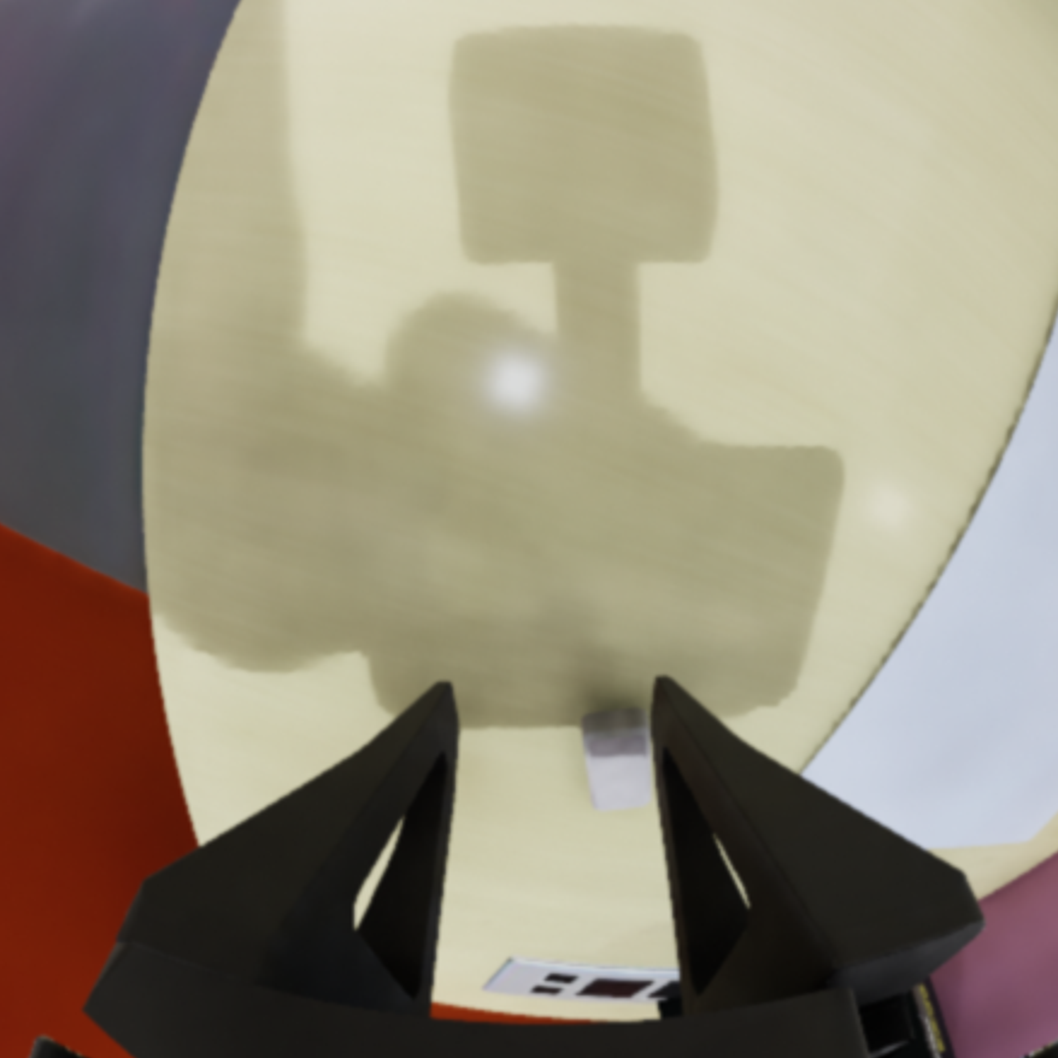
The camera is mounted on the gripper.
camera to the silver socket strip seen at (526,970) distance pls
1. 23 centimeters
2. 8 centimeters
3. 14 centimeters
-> 1.
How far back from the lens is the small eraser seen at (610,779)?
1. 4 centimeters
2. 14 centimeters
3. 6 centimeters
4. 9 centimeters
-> 2.
